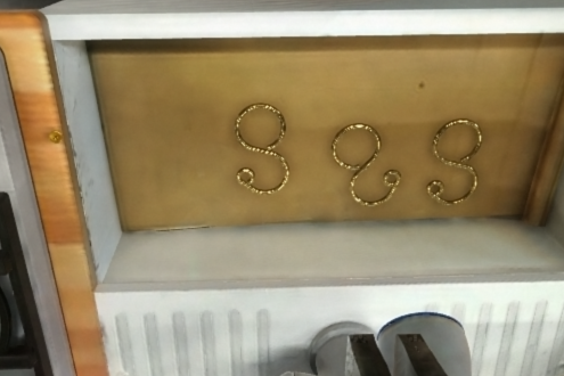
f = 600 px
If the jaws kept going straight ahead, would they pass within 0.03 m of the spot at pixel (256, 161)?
no
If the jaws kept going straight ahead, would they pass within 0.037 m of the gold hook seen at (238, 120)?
no
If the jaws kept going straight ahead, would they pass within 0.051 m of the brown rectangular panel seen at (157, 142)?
no
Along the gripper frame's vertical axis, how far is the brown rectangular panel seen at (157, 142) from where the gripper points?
The up/down move of the end effector in its own frame that lines it up with the brown rectangular panel seen at (157, 142) is 4.2 cm up.
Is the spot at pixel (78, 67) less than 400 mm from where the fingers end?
yes
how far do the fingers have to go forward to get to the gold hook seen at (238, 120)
The gold hook seen at (238, 120) is 27.2 cm ahead.
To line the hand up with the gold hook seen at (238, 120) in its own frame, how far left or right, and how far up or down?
To center the gold hook seen at (238, 120) on the tool axis, the gripper moves 5.2 cm left and 5.7 cm up.
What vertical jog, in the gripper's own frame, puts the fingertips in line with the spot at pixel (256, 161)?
The gripper's vertical error to the spot at pixel (256, 161), expressed in its own frame, is 2.8 cm up.
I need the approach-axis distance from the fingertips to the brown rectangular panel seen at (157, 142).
27.8 cm or so.
